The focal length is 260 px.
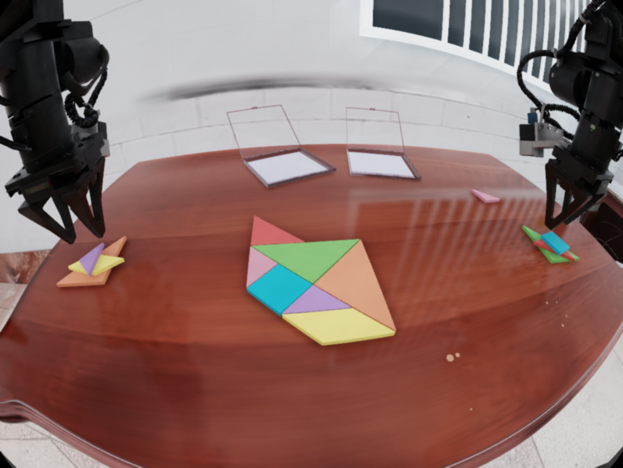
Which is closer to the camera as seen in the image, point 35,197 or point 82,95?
point 35,197

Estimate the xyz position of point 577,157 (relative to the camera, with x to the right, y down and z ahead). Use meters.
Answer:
(0.286, -0.082, 0.169)

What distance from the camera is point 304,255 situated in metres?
0.238

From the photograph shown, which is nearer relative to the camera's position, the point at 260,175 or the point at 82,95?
the point at 82,95

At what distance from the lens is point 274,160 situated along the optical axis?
0.434 metres

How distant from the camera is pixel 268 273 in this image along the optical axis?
0.218 metres

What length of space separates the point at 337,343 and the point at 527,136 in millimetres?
357

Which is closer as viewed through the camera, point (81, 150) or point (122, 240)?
point (81, 150)

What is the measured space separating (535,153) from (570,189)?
0.089 m

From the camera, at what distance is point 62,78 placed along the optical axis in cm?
12.7

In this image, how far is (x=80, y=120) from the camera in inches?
6.45

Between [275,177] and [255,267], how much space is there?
0.190 meters

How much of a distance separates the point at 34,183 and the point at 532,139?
55.1 centimetres

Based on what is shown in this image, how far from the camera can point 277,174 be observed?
386 millimetres

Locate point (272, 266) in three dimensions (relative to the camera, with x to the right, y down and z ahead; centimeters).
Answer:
(-3.4, 2.8, 22.5)

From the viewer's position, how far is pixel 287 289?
20.4 centimetres

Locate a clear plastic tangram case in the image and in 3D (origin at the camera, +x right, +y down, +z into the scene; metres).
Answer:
(380, 145), at (0.135, -0.172, 0.481)

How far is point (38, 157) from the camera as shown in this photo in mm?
124
